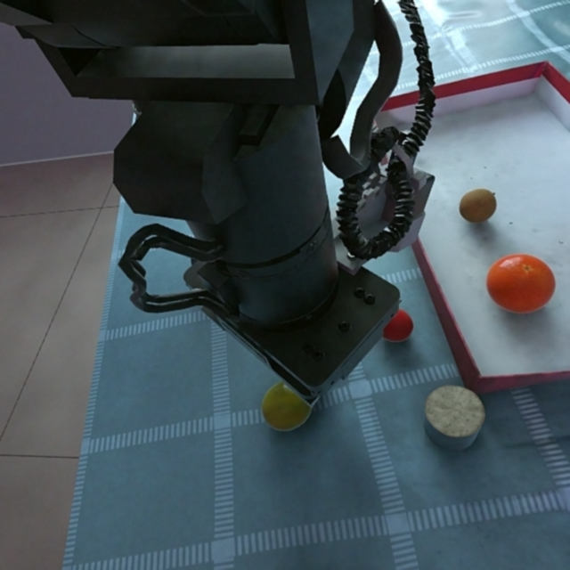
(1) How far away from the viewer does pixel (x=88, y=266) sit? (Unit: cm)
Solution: 129.5 cm
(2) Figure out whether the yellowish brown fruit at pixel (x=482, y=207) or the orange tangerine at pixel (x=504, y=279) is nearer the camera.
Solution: The orange tangerine
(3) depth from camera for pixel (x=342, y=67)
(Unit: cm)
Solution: 16.0 cm
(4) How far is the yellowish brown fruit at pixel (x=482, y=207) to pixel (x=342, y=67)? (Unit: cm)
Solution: 23.0 cm
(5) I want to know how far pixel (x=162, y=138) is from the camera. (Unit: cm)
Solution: 11.4 cm
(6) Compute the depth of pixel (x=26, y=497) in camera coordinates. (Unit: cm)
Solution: 92.2 cm
